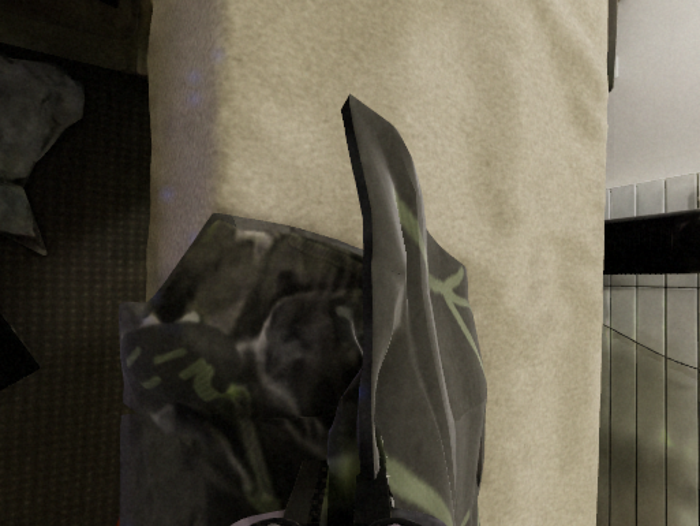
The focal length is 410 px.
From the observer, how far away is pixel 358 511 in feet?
0.272

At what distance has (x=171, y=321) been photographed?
0.192 m

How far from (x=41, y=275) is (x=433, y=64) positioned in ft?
3.602

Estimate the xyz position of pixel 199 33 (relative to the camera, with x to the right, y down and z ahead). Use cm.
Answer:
(-9.3, -14.2, 25.9)

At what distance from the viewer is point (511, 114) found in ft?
1.057

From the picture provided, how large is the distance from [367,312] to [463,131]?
24.1cm

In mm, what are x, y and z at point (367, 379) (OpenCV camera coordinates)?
(4, 29, 102)

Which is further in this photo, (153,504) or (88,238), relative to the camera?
(88,238)

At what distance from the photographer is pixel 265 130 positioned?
0.232 meters

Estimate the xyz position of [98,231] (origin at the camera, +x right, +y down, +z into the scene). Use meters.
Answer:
(-0.643, -0.080, 1.076)

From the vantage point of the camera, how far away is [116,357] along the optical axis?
108.6cm

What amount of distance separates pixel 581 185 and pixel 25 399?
1.226 m

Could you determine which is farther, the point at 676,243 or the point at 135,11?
the point at 676,243

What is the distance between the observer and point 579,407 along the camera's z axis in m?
0.362

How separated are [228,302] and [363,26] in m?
0.192

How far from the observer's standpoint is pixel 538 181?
1.106 ft

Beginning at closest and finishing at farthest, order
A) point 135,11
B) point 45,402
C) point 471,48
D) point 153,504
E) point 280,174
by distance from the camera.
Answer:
point 153,504
point 280,174
point 471,48
point 135,11
point 45,402

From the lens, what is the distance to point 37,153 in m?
1.006

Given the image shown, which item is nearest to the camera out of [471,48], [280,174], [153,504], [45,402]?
[153,504]

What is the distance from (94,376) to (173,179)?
951 millimetres

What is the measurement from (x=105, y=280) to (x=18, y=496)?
1.743ft

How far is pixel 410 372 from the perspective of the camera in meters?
0.142

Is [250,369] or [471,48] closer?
[250,369]
